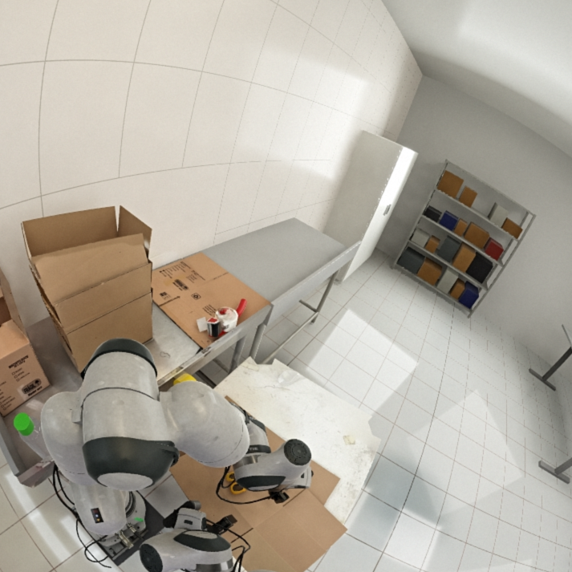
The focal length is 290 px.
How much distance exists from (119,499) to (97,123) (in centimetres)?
108.2

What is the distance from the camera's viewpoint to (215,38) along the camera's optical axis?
2.862 feet

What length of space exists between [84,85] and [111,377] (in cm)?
91.6

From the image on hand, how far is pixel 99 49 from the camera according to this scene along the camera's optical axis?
1.867 feet

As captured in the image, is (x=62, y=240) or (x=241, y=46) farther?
(x=241, y=46)

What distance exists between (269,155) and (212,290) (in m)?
0.914

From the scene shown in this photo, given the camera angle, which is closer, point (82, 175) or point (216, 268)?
point (82, 175)

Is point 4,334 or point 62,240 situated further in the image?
point 62,240

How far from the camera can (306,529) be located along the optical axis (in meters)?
0.721

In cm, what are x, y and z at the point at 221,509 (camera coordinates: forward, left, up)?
(72.0, 20.8, -70.6)

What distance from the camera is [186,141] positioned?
3.701 feet

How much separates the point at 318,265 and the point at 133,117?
1.409 metres

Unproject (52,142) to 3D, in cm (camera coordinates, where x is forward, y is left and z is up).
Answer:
(64.5, 75.0, 45.6)

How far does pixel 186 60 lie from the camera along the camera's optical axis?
854 millimetres

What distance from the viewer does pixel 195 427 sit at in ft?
1.080

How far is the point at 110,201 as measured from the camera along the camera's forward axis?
0.982 metres

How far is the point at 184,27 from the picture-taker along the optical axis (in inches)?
29.14

